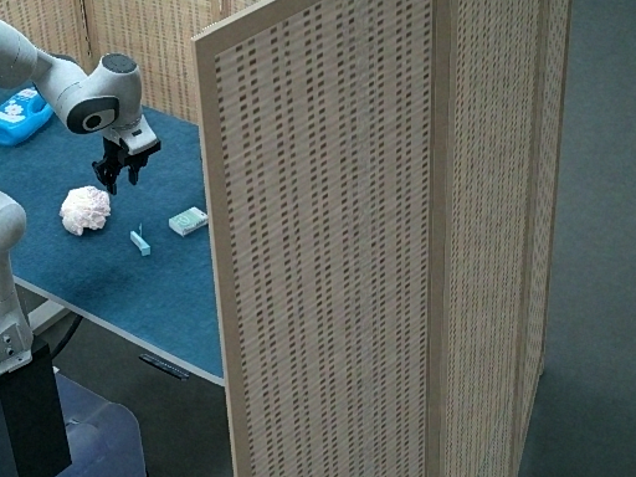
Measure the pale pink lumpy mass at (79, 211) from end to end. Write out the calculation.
True span ≈ 11.9 cm
Opposite edges: (59, 216), (109, 204)
Span in pixels = sqrt((109 - 59)^2 + (216 - 204)^2) = 51 px
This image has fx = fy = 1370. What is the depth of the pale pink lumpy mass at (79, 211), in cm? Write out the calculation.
Depth = focal length * true span / span in pixels = 1370 * 11.9 / 51 = 319.7 cm
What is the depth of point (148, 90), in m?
4.062
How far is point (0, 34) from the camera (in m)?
2.419
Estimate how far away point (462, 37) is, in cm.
214.6
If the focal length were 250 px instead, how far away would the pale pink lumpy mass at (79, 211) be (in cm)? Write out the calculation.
Depth = focal length * true span / span in pixels = 250 * 11.9 / 51 = 58.3 cm
